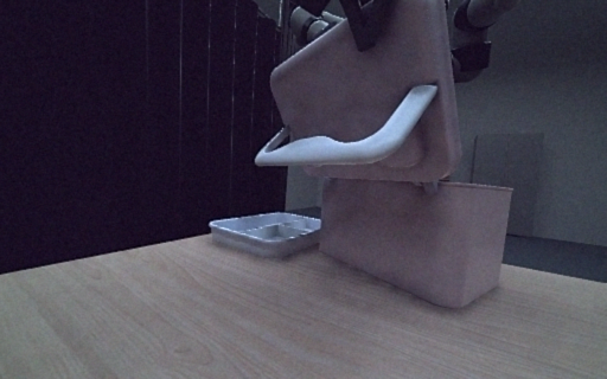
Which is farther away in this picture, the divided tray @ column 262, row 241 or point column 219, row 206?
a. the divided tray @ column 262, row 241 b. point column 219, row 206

b. point column 219, row 206

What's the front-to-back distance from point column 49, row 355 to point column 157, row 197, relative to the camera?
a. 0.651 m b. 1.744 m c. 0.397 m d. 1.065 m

d. 1.065 m

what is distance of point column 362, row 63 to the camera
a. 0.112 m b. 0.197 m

b. 0.197 m

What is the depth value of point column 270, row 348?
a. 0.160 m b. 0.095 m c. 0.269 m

a. 0.160 m

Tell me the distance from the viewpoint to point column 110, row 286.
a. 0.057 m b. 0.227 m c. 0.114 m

b. 0.227 m

